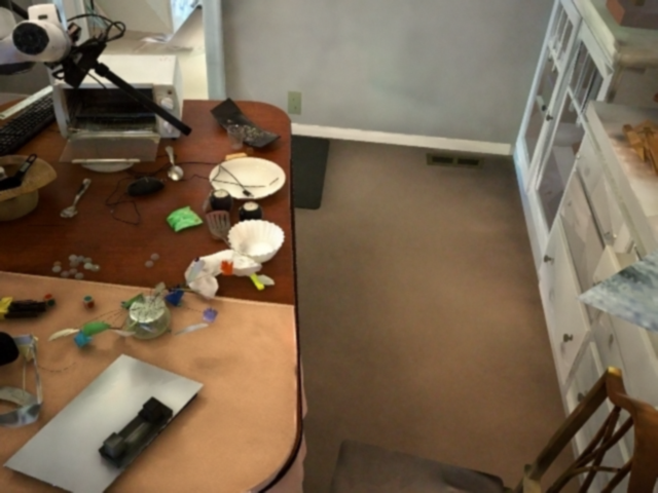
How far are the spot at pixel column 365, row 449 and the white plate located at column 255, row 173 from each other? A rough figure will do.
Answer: 86 centimeters.
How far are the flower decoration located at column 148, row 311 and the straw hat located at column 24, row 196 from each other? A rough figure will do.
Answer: 57 centimeters.
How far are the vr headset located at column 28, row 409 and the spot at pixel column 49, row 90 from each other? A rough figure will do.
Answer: 147 centimeters.
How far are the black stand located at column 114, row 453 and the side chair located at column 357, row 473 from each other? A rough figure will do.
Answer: 64 centimeters.
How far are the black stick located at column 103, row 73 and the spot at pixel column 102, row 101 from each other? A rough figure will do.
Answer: 45 centimeters.
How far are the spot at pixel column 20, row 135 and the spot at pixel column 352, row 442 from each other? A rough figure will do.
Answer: 139 centimeters.
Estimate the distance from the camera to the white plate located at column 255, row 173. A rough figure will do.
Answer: 193 centimeters.
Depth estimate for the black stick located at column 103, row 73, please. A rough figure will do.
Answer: 174 centimeters.
